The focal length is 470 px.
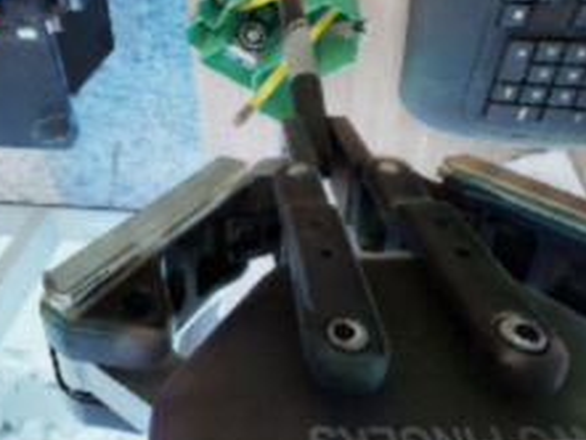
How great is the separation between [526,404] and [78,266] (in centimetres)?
7.1

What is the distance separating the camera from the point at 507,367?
75 millimetres

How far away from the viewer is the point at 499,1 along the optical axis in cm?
36.6

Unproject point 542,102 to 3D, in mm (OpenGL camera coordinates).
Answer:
(197, 103, -414)

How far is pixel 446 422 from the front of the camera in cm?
7.3

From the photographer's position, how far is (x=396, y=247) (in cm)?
10.9

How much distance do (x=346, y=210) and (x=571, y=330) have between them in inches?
2.50

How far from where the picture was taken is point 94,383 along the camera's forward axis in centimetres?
8.4

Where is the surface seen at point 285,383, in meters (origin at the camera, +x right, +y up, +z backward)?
(-0.003, -0.023, -0.075)

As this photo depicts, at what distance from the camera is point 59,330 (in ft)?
0.247

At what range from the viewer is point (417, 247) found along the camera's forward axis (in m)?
0.097

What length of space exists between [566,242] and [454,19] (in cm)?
32.6

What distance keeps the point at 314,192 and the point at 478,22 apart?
1.101 feet

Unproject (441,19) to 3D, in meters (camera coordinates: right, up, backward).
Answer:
(0.115, 0.166, -0.385)

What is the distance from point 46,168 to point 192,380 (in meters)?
1.649

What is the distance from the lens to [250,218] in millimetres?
117

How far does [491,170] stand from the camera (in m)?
0.121
